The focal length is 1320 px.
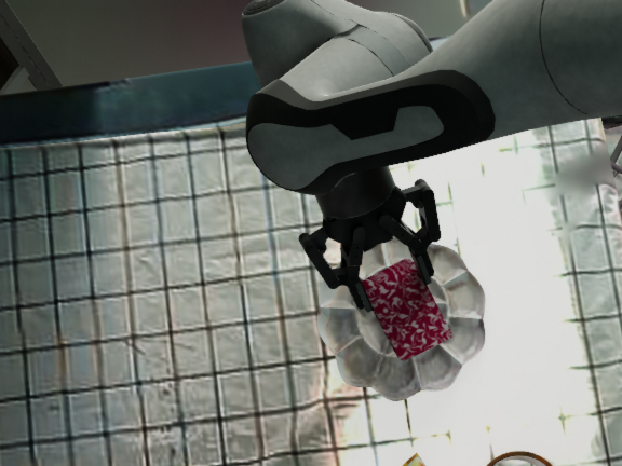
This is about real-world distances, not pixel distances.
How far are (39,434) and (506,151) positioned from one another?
1.885ft

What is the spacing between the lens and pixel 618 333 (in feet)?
4.458

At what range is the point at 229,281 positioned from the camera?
139.2 centimetres

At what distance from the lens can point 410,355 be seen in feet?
4.291

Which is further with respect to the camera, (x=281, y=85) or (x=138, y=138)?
(x=138, y=138)

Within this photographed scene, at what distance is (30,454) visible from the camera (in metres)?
1.355

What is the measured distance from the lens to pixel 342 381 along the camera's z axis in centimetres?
135.9

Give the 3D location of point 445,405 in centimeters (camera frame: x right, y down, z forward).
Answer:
(13.7, 17.6, 134.9)

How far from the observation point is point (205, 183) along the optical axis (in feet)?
4.659

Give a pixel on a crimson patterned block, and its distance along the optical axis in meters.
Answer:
(411, 298), 1.322 meters

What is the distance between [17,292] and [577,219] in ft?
1.957

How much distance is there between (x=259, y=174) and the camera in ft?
4.659

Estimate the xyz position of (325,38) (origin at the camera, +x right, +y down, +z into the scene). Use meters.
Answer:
(0.012, -0.164, 1.110)

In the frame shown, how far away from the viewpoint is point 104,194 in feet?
4.667

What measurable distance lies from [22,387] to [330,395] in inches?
12.70

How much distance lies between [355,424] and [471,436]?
0.117 metres

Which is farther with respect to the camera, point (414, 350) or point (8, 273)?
point (8, 273)
